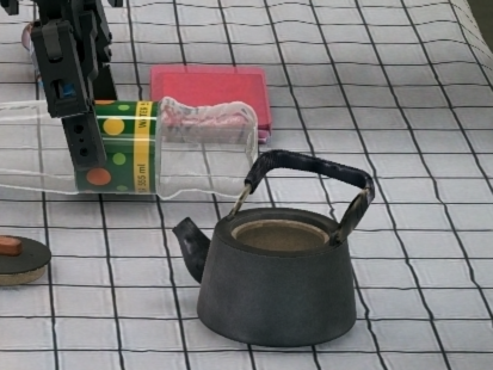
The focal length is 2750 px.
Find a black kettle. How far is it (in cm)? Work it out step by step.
Pixel: (250, 297)
Opposite edges: (174, 233), (350, 259)
Size in the image = √((350 − 174)² + (259 − 233)²) = 178 px
Real size ≈ 11.1 cm
Distance = focal length × real size ÷ size in the image = 2750 × 11.1 ÷ 178 = 171.5 cm
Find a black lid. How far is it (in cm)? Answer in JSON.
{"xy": [20, 264], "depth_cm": 169.8}
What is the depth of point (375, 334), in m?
1.646
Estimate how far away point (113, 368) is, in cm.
159.3
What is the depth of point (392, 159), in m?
1.921
